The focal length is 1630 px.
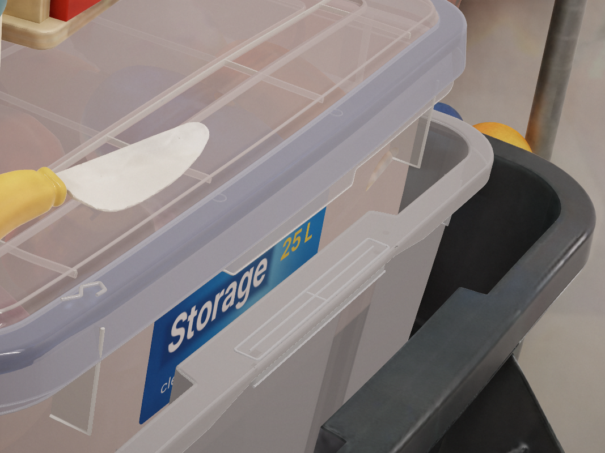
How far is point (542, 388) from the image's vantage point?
154.6 cm

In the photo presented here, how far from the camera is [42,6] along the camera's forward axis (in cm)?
68.9

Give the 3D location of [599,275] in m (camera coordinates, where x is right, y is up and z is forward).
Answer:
(0.267, -0.044, 1.468)

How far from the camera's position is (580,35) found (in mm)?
1384

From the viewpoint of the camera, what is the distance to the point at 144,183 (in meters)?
0.605

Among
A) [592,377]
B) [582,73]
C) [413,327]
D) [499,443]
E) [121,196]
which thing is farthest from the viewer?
[592,377]

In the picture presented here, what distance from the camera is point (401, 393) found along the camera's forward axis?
639mm

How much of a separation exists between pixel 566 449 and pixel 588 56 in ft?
1.304

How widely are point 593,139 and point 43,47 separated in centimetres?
81.3

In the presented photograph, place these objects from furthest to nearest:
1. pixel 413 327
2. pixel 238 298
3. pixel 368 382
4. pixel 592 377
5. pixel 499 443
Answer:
pixel 592 377 > pixel 413 327 > pixel 499 443 > pixel 238 298 > pixel 368 382

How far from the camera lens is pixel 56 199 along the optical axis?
58.4 centimetres

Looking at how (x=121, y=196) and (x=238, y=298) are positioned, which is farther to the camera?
(x=238, y=298)

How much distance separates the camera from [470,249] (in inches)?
33.68

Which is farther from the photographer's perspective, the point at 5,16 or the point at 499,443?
the point at 499,443

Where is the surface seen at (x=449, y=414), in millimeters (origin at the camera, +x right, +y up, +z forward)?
(59, -75, 653)

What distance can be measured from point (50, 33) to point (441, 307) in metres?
0.203

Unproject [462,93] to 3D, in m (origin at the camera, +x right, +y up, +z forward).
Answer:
(0.143, 0.120, 1.461)

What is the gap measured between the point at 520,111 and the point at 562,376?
26.3 centimetres

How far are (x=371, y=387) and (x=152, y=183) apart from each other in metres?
0.120

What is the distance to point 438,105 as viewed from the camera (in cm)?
133.7

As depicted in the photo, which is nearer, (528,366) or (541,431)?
(541,431)

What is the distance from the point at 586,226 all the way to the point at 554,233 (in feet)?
0.062

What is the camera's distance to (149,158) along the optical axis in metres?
0.616
